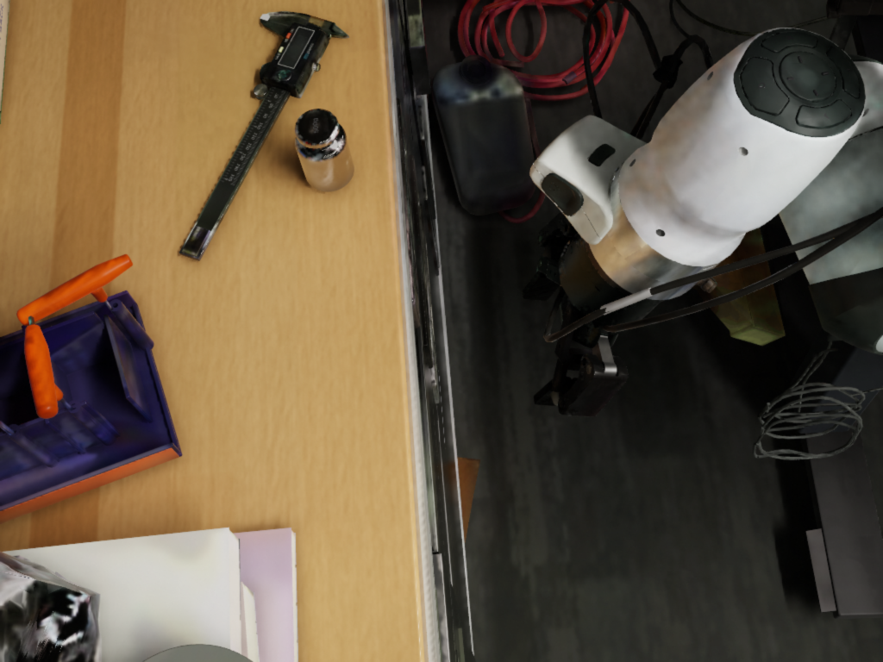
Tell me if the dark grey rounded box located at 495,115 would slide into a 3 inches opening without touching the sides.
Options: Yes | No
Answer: No
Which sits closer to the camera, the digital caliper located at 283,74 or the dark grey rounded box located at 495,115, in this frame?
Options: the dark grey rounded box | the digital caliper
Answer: the digital caliper
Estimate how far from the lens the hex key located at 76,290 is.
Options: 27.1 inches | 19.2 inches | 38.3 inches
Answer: 27.1 inches
